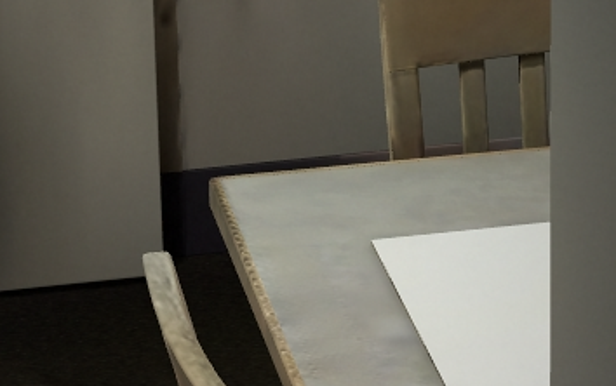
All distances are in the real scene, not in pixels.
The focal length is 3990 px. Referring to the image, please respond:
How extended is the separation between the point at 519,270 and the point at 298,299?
0.201 meters

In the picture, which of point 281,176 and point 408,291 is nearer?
point 408,291

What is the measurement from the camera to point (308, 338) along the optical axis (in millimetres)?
3440

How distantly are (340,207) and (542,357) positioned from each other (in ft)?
1.222

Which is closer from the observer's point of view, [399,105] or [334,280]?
[334,280]

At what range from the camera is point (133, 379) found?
16.639 ft

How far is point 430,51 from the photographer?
3890 mm

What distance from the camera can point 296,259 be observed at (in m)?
3.588

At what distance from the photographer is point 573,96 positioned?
4.823 ft

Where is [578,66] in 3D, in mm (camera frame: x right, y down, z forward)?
(99, -46, 1458)

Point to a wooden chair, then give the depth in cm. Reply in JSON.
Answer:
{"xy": [491, 4], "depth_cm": 390.1}

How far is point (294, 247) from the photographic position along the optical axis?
142.19 inches

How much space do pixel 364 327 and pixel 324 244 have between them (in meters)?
0.179

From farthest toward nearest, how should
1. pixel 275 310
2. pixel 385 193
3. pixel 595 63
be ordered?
pixel 385 193, pixel 275 310, pixel 595 63

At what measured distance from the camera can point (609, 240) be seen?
1.437 meters

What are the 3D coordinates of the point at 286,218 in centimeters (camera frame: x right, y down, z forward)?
(-2.0, 2.3, 367.2)

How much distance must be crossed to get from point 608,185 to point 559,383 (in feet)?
0.435

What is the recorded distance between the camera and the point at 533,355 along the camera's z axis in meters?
3.387
